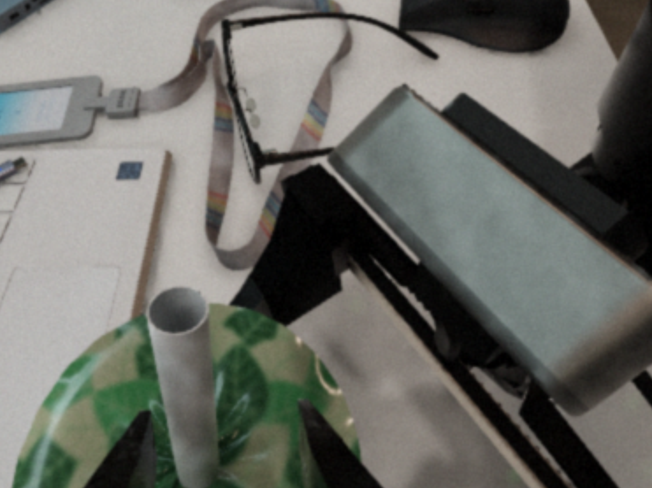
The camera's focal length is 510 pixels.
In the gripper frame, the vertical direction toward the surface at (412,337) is down.
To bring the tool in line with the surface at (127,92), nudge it left.
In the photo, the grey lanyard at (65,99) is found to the left of the gripper.
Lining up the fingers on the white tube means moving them 1 cm left and 2 cm up.
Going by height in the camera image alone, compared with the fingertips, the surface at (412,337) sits higher.
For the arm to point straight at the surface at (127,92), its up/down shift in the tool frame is 2 cm up.
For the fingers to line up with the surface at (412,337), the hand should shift 7 cm right.
